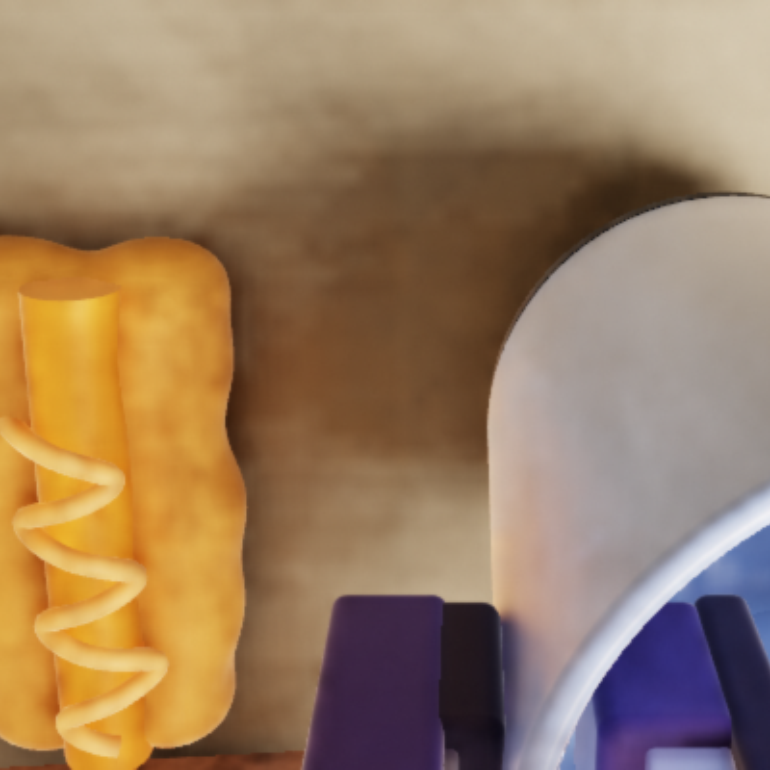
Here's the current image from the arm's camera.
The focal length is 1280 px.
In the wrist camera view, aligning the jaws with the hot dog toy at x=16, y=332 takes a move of 8.0 cm left and 1.0 cm up.
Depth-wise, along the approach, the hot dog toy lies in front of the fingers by 8.1 cm.
